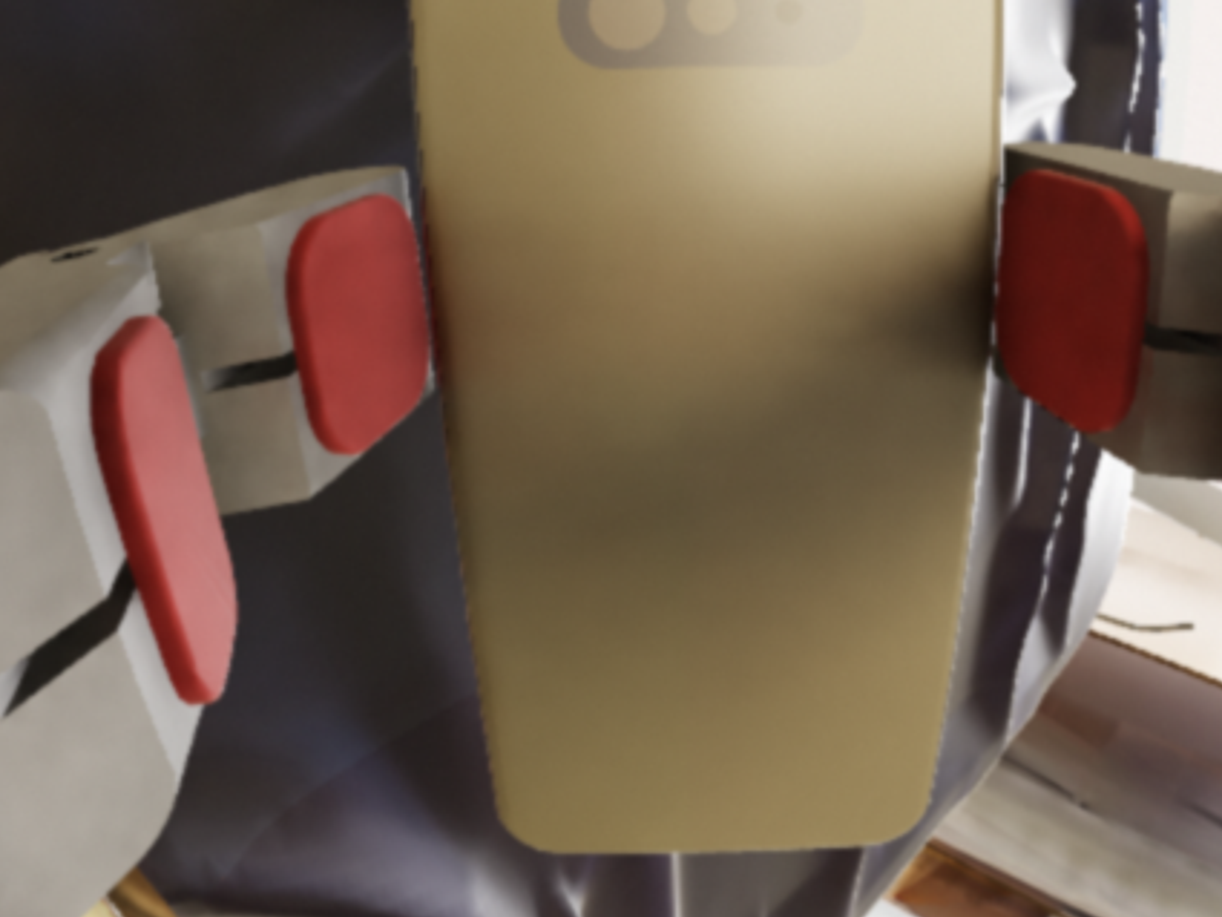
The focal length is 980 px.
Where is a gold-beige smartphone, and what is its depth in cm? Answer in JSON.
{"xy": [818, 93], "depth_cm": 12.1}
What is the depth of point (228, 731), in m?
0.27
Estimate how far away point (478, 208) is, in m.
0.13
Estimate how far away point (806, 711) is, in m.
0.16
